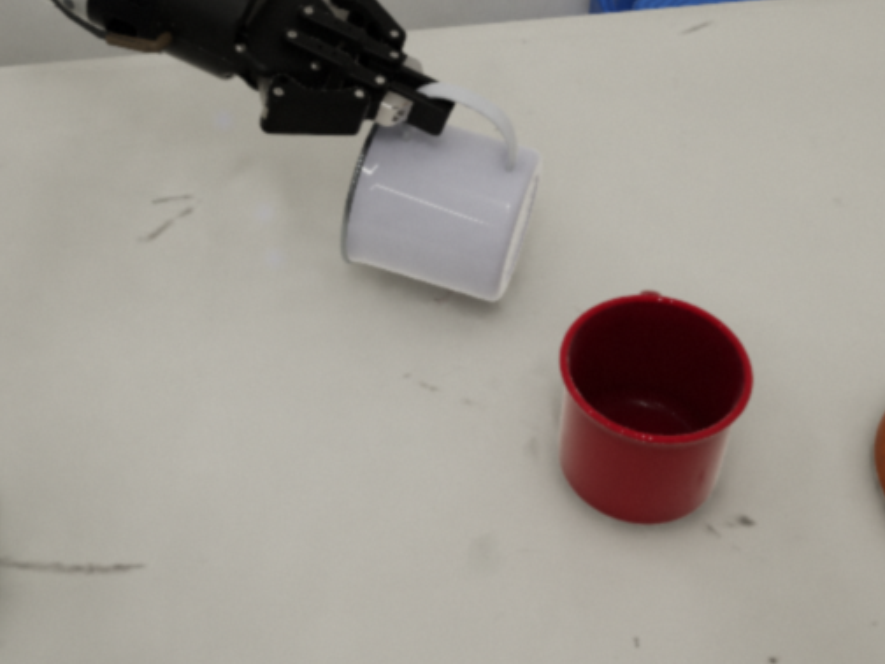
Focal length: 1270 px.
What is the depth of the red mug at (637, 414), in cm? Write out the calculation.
True size ≈ 12.5 cm
Opposite edges: (598, 512), (683, 302)
Size in pixels = √((683 - 598)² + (512 - 302)²) = 227 px
Depth = focal length · true size / size in pixels = 1270 · 12.5 / 227 = 69.9 cm
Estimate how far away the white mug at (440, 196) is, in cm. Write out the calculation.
True size ≈ 12.3 cm
Opposite edges: (420, 279), (468, 89)
Size in pixels = √((468 - 420)² + (279 - 89)²) = 196 px
Depth = focal length · true size / size in pixels = 1270 · 12.3 / 196 = 79.7 cm
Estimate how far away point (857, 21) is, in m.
1.04
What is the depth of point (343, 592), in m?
0.68
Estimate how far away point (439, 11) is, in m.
1.24
